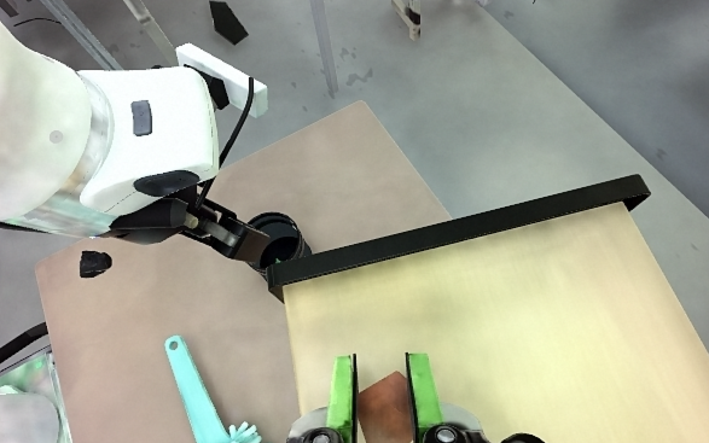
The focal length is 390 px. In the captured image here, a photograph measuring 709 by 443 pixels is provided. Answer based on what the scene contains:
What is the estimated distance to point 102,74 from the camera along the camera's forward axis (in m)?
0.215

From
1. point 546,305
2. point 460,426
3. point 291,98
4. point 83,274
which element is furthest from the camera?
point 291,98

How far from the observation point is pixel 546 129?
1.634 meters

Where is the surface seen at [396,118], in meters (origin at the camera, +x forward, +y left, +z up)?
(1.723, -0.188, 0.454)

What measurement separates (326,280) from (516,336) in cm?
10.2

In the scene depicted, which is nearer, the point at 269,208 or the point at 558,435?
the point at 558,435

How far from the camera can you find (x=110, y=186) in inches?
7.81

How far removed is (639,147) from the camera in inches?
61.52

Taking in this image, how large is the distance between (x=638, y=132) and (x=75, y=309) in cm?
194.7

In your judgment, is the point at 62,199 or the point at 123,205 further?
the point at 123,205

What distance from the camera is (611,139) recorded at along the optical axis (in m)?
1.589

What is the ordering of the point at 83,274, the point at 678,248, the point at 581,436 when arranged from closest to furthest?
1. the point at 581,436
2. the point at 83,274
3. the point at 678,248

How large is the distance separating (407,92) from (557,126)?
0.659 meters

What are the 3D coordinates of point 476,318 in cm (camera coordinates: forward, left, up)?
(19.8, -6.3, -5.0)

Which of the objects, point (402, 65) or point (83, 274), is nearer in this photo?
point (83, 274)

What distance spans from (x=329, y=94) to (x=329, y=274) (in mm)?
1714

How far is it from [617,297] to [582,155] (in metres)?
1.619

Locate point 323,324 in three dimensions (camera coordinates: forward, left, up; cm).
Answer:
(20.4, 1.6, -5.4)

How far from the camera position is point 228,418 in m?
0.503

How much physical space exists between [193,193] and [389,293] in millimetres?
166

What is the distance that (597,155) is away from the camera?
5.138 ft

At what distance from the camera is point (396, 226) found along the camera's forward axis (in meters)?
0.591

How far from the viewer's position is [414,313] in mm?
202
